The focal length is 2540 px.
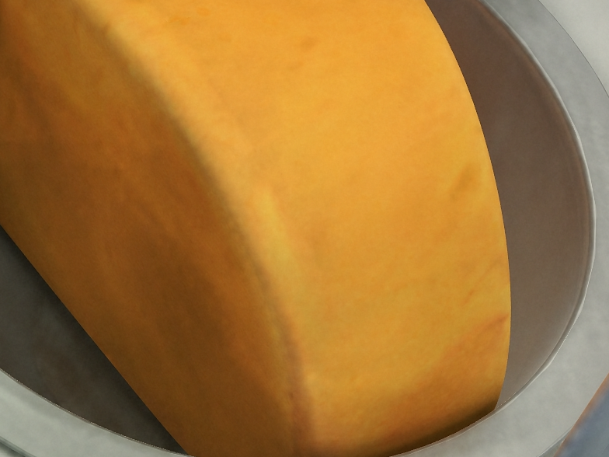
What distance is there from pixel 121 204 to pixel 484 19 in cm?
9.8

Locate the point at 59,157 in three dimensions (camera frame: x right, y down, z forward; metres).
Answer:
(-0.045, -0.013, 0.471)

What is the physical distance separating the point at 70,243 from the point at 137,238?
3.5 cm

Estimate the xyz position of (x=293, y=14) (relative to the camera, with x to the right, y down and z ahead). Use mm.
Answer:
(-2, -36, 423)

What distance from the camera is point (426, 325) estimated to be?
426 millimetres

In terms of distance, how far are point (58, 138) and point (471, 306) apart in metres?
0.087

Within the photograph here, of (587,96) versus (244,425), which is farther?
(587,96)

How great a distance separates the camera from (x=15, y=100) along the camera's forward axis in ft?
1.565

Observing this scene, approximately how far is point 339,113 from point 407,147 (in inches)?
0.50

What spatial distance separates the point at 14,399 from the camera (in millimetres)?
420

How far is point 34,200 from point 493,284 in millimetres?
106

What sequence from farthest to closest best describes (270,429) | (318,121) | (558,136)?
(558,136), (270,429), (318,121)

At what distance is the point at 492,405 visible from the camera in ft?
1.489

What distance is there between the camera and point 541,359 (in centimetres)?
47.1

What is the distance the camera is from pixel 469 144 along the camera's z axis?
0.422 m

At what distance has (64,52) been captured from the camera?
444mm

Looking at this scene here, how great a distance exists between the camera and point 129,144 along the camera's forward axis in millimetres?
436

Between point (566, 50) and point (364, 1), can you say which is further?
point (566, 50)

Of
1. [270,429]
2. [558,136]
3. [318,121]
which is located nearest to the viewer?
[318,121]

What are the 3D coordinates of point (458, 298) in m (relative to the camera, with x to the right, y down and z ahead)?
(0.026, 0.012, 0.427)

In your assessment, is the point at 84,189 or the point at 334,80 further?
the point at 84,189

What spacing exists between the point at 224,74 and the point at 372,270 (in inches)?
1.58

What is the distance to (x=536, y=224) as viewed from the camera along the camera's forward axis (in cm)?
50.3
